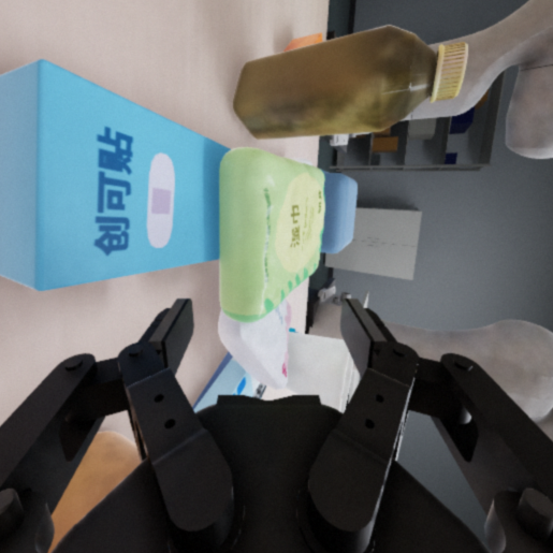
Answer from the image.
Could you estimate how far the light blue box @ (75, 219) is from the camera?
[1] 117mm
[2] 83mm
[2] 83mm
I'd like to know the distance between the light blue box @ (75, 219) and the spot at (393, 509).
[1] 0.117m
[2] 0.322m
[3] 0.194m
[1] 0.117m
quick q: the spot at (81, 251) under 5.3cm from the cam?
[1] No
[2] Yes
[1] No
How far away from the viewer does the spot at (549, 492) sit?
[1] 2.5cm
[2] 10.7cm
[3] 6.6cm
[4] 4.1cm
[3] 6.6cm
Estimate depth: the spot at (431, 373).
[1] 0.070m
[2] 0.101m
[2] 0.101m
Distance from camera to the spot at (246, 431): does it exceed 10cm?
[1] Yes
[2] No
[2] No
